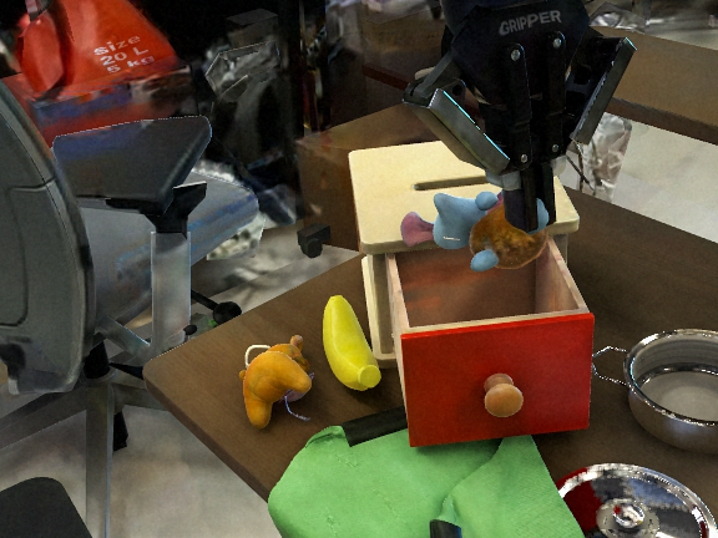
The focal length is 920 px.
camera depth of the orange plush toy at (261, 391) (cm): 63
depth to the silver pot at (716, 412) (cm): 62
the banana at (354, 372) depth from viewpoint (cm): 64
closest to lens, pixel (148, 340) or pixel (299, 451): pixel (299, 451)
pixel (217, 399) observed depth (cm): 67
